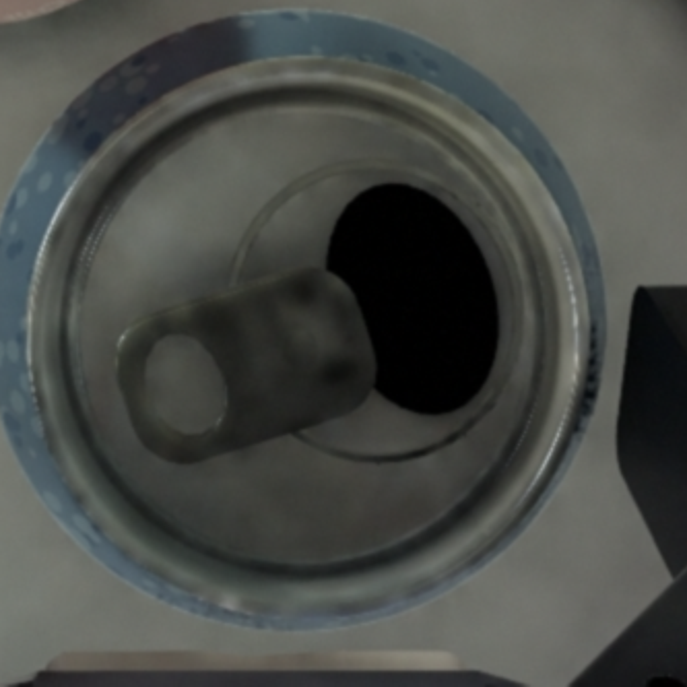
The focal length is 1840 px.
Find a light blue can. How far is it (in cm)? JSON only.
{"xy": [386, 362], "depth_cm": 17.8}
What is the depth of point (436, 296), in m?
0.177
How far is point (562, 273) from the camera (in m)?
0.174
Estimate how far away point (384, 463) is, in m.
0.178
